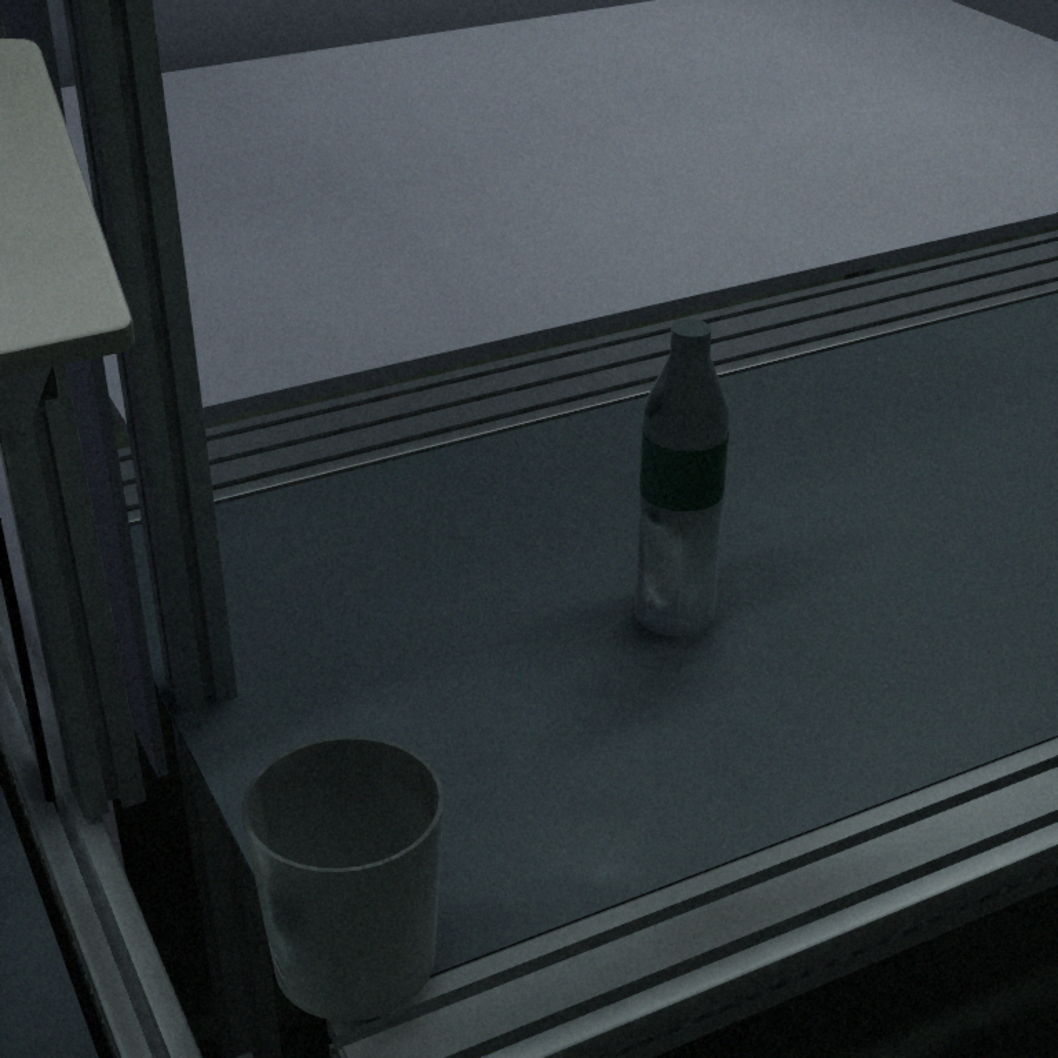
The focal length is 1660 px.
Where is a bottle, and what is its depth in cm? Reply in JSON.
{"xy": [679, 459], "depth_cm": 84.2}
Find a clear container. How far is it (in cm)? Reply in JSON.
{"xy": [368, 885], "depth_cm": 63.7}
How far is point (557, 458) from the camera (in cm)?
106.3
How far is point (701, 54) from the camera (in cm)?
175.3
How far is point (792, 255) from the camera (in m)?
1.318
